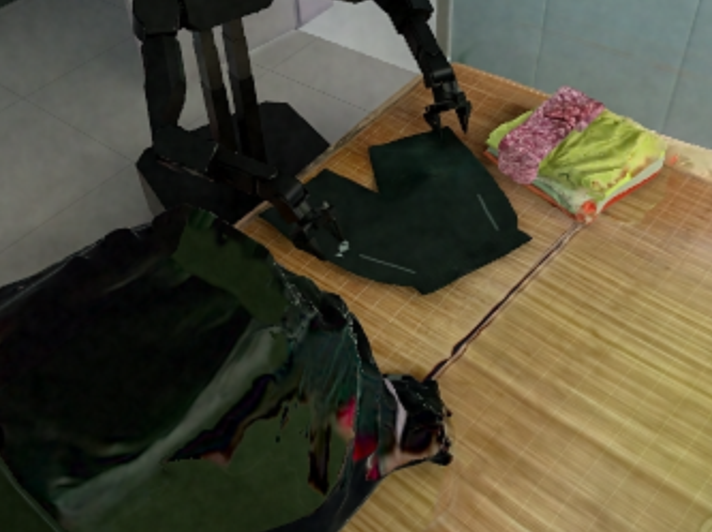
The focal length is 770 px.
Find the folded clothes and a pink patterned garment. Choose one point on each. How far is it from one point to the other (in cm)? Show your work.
Folded clothes: at (651, 169), depth ≈ 194.9 cm
Pink patterned garment: at (559, 116), depth ≈ 198.8 cm
Difference in the image plane ≈ 26.1 cm
Depth difference = 198.8 - 194.9 = 3.9 cm
Straight-line distance = √(difference in the image plane² + depth difference²) = √(26.1² + 3.9²) = 26.4 cm
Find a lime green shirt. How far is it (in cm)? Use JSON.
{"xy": [584, 169], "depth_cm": 189.1}
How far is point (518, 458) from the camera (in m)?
1.494
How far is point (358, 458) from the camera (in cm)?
135.8
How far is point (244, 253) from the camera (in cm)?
139.9
